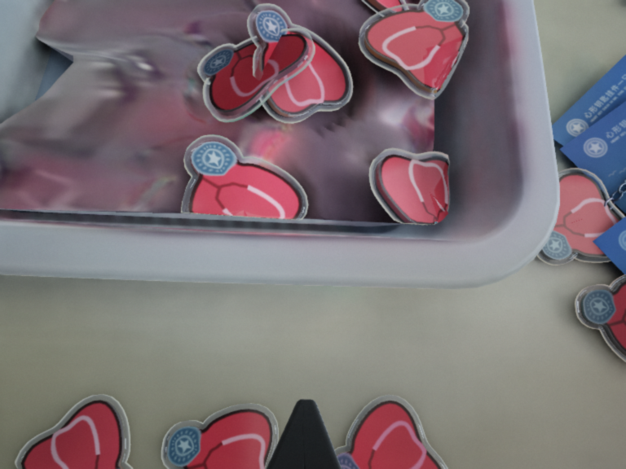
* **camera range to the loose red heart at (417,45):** 8 in
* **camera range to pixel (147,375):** 9 in
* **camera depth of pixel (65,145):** 9 in
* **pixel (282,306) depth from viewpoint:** 9 in
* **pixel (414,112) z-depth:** 9 in
